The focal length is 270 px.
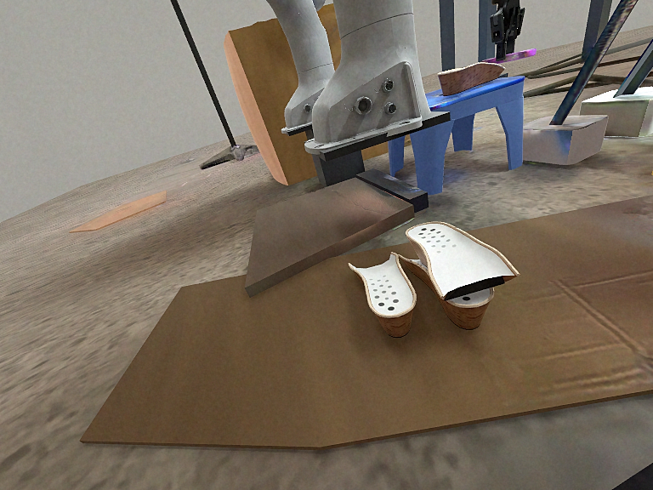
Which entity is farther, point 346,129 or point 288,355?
point 346,129

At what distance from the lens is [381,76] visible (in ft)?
1.258

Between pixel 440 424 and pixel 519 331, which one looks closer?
pixel 440 424

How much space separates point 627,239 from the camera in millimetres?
376

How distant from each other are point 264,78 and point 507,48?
2.375ft

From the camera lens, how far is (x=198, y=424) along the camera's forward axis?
12.08 inches

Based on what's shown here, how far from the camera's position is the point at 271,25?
862mm

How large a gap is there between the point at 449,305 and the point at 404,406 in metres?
0.118

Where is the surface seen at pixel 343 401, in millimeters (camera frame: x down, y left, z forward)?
(167, -18, 286)

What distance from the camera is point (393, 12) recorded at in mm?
361

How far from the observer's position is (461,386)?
0.269 meters

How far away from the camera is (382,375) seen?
0.300 metres

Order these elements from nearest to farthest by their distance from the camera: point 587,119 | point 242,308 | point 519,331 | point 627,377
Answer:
point 627,377 → point 519,331 → point 242,308 → point 587,119

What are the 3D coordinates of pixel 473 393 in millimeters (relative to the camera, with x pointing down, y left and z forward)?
(143, -142, 261)

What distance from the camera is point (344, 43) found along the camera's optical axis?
403mm

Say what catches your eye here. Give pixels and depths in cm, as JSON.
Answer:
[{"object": "sole", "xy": [392, 280], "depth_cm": 37.2}, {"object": "grey block", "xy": [574, 145], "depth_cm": 59.4}]

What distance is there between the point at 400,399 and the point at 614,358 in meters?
0.203

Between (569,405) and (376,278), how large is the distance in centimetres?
22.9
